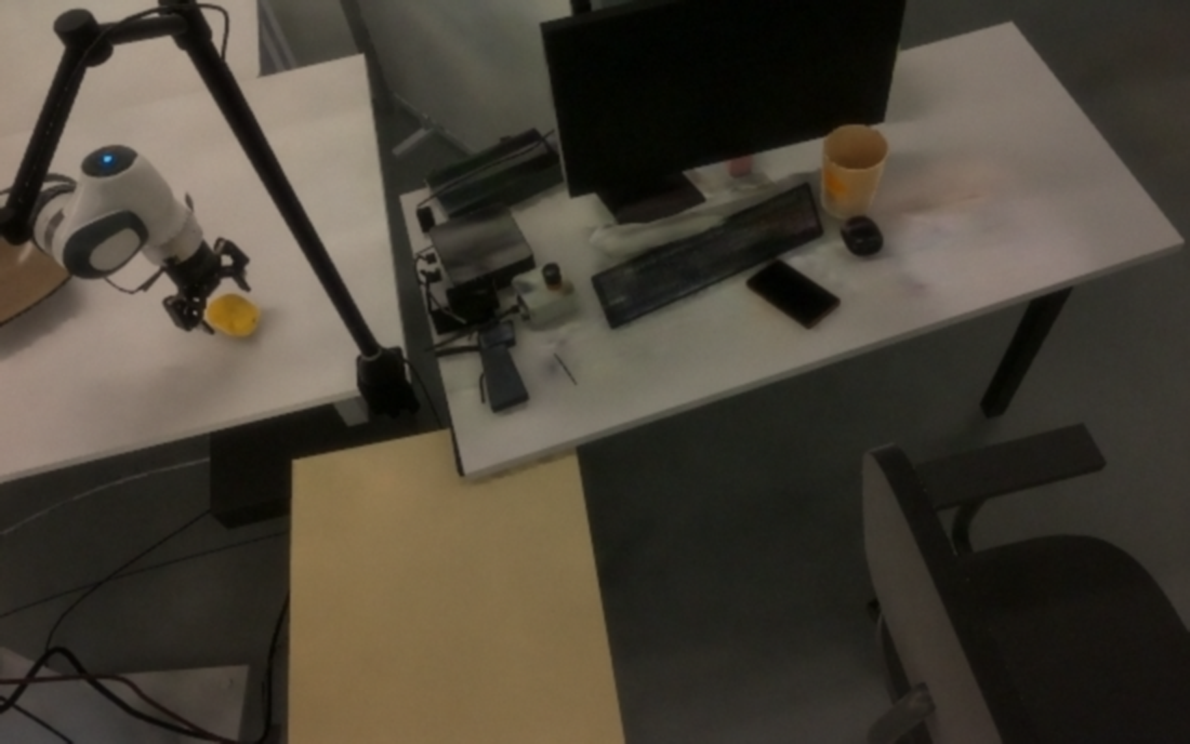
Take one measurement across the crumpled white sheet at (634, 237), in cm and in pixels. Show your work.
Physical span ≈ 20.9 cm
Endpoints: (589, 243), (709, 228)
Apparent span = √((709 − 589)² + (243 − 228)²) = 121 px
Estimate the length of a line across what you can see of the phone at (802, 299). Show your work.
Physical span ≈ 13.4 cm
Endpoints: (760, 271), (826, 315)
Apparent span = √((826 − 760)² + (315 − 271)²) = 79 px
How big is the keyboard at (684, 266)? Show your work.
Physical span ≈ 41.0 cm
Endpoints: (600, 303), (816, 208)
Apparent span = √((816 − 600)² + (303 − 208)²) = 236 px
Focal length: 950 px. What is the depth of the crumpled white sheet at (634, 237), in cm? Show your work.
Distance from the camera = focal length × physical span / apparent span = 950 × 20.9 / 121 = 164.1 cm
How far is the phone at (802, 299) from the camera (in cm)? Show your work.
Distance from the camera = focal length × physical span / apparent span = 950 × 13.4 / 79 = 161.1 cm
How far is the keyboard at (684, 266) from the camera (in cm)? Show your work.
Distance from the camera = focal length × physical span / apparent span = 950 × 41.0 / 236 = 165.0 cm
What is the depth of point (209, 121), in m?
1.862
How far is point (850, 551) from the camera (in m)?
2.060
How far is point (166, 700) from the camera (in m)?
2.021
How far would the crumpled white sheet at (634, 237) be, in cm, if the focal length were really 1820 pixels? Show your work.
Distance from the camera = focal length × physical span / apparent span = 1820 × 20.9 / 121 = 314.4 cm
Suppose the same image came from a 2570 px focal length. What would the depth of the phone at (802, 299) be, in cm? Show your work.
Distance from the camera = focal length × physical span / apparent span = 2570 × 13.4 / 79 = 435.9 cm
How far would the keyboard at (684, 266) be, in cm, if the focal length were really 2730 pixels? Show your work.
Distance from the camera = focal length × physical span / apparent span = 2730 × 41.0 / 236 = 474.3 cm
